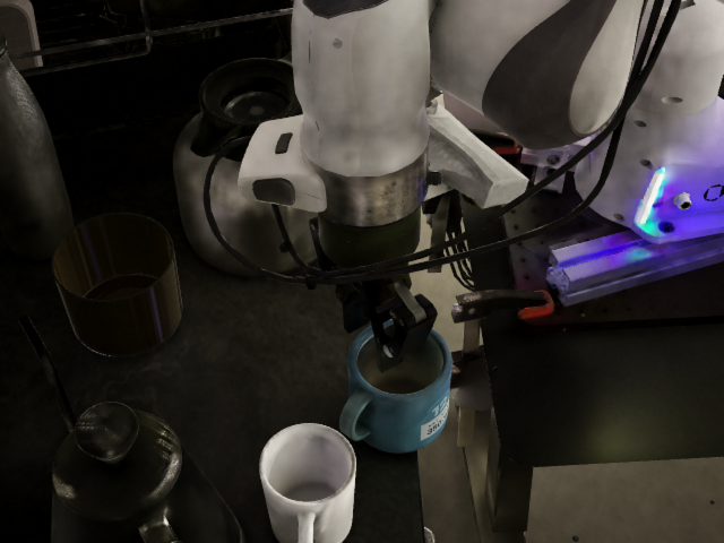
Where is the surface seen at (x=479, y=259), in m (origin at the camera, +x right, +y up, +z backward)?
(0.131, 0.013, -1.230)

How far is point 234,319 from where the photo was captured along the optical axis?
40.10 inches

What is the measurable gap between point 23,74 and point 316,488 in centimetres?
47.4

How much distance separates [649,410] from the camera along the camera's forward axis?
1090mm

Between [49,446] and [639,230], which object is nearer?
[49,446]

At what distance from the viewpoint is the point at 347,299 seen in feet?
2.907

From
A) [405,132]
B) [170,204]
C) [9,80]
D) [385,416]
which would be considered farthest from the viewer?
[170,204]

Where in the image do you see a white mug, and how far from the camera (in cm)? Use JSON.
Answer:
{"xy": [295, 491], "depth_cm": 88.9}

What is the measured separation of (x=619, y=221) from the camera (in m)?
1.160

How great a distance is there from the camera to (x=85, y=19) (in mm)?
1315

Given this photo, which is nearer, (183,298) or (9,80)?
(9,80)

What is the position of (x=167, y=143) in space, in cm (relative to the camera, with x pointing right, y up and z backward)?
(-20.0, 13.2, -112.8)

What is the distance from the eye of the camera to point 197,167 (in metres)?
0.995

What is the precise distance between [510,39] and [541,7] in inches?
1.03

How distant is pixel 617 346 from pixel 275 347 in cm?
37.6

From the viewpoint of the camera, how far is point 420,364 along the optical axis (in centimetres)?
93.5

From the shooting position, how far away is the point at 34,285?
1.048m

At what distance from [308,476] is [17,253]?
389 millimetres
